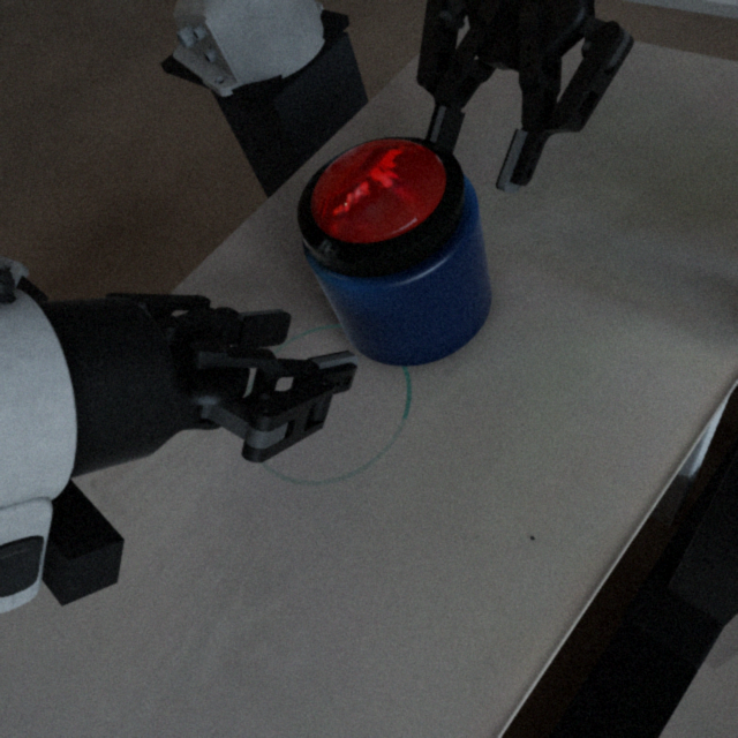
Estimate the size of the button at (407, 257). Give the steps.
Real size ≈ 14.1 cm
Edge pixels: (351, 146), (454, 351)
Size in pixels = √((454 − 351)² + (351 − 146)²) = 229 px
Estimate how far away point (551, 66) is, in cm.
39.8
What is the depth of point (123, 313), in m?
0.268
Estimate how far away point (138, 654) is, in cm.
36.8
